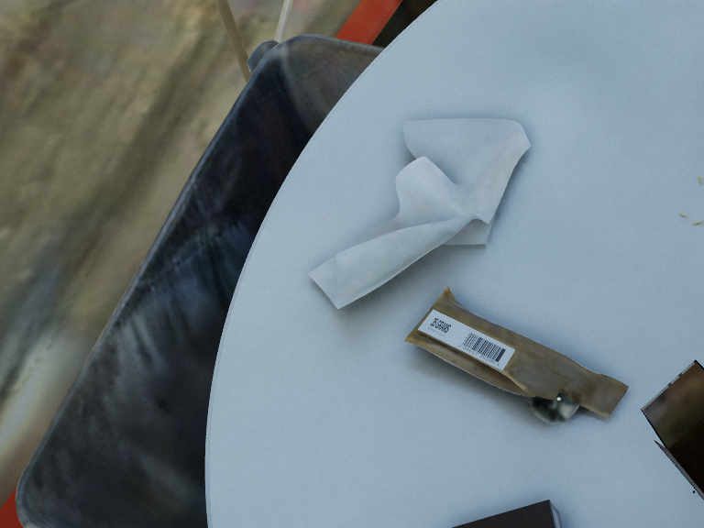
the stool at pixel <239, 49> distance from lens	2.4 metres
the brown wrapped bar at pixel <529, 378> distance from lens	1.3 metres
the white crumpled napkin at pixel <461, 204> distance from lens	1.4 metres
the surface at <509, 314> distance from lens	1.4 metres
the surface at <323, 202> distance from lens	1.5 metres
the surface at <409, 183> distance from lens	1.4 metres
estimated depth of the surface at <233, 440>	1.4 metres
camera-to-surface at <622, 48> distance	1.4 metres
